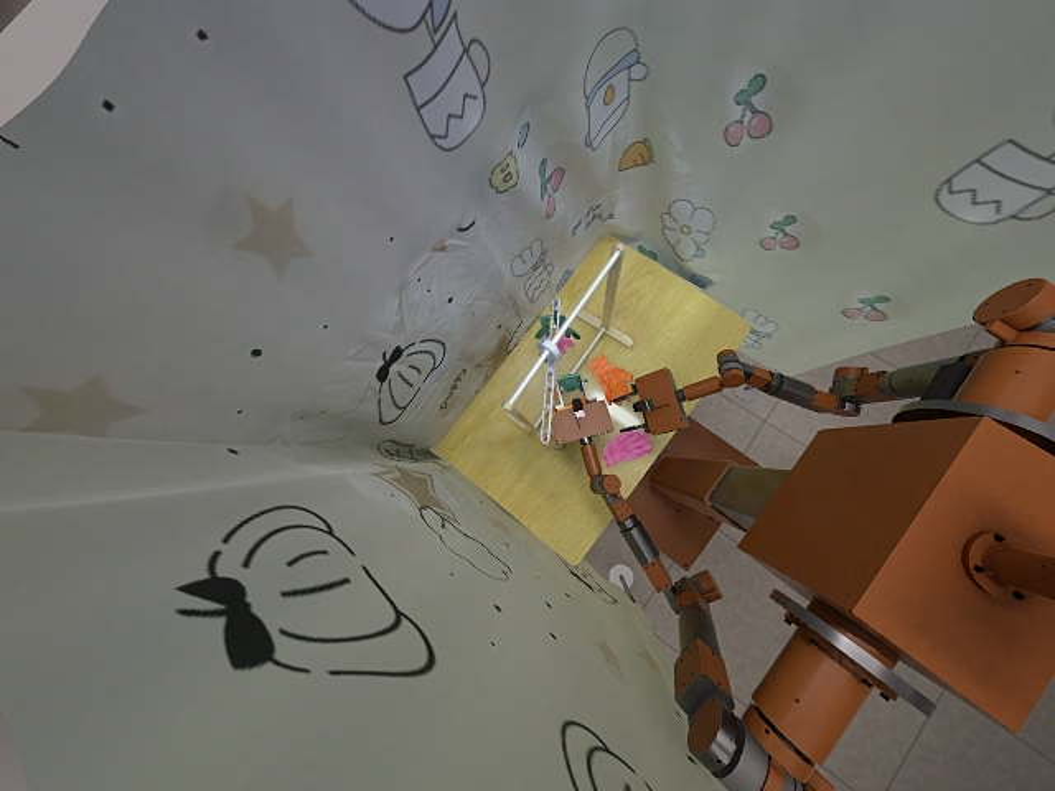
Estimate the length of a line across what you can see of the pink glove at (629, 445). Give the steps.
Real span ≈ 15.3 cm
Endpoints: (601, 454), (647, 440)
Span in the image = sqrt((647 - 601)^2 + (454 - 440)^2) = 48 px
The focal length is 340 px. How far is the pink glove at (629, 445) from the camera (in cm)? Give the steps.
Depth = focal length * real span / span in the image = 340 * 15.3 / 48 = 108.4 cm
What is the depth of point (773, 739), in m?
0.415
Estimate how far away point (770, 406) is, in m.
1.785
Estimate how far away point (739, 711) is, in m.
1.589
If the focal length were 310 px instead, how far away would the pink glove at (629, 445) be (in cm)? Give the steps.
Depth = focal length * real span / span in the image = 310 * 15.3 / 48 = 98.8 cm
